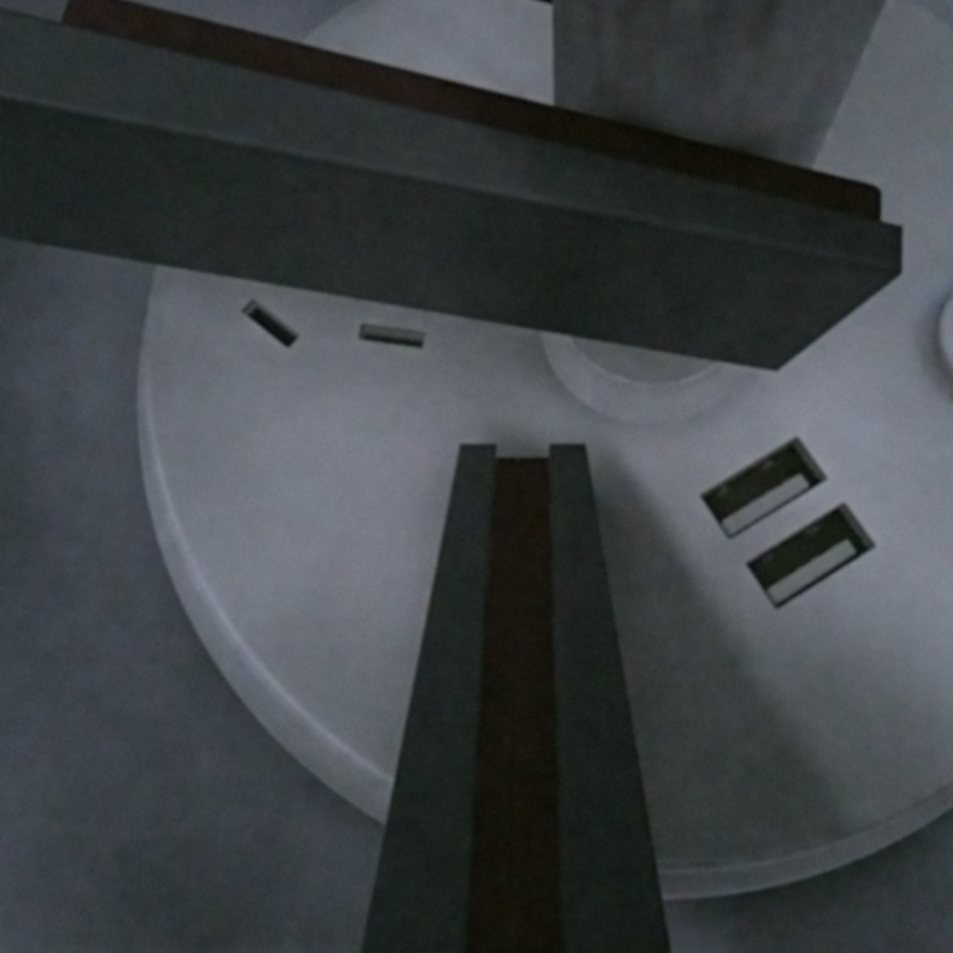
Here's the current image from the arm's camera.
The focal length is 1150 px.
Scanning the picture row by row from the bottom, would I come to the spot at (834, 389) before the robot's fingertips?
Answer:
no
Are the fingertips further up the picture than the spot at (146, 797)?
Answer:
yes
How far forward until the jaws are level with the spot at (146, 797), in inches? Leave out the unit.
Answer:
0.3
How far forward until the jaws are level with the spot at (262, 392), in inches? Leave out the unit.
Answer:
0.7
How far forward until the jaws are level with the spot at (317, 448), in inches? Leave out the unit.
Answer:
0.5
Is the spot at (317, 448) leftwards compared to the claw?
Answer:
yes
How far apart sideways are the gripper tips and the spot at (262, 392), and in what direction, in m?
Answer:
0.029 left
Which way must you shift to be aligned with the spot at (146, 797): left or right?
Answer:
left
